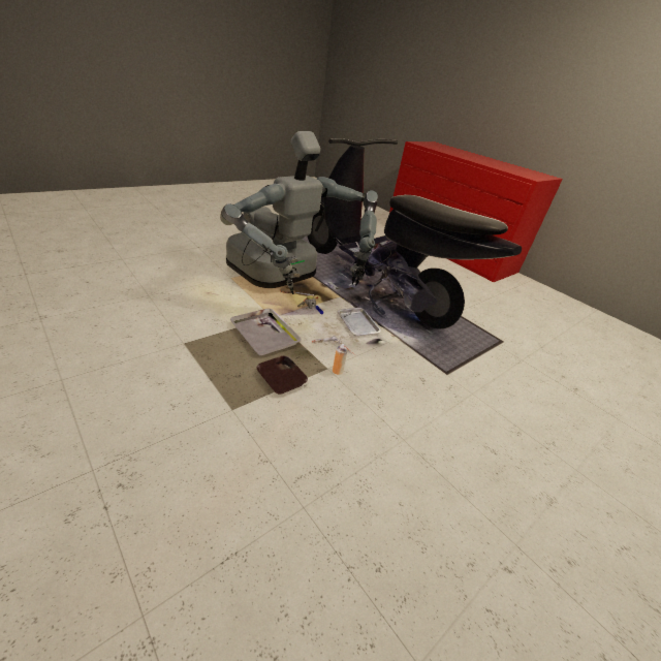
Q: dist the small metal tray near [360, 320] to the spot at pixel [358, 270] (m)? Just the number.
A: 0.35
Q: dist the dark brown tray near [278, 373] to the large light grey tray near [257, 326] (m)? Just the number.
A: 0.47
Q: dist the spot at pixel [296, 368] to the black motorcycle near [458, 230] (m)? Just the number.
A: 1.22
